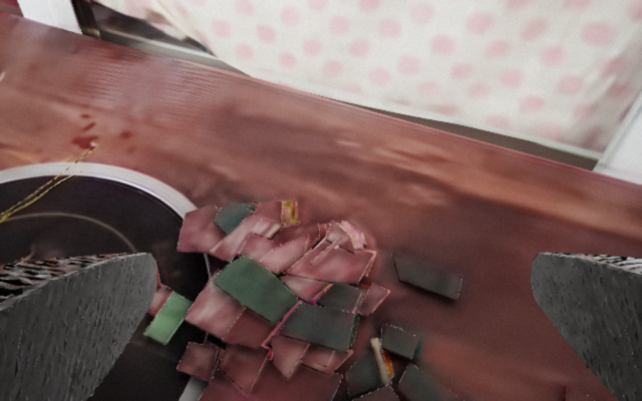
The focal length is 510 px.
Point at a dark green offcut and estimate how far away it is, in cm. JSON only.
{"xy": [323, 327], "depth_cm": 35.4}
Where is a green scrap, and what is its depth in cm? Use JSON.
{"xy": [170, 319], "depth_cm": 37.1}
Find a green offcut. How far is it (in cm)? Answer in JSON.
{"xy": [247, 291], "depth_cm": 36.5}
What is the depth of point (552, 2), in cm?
50.8
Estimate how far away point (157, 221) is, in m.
0.438
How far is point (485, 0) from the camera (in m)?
0.530
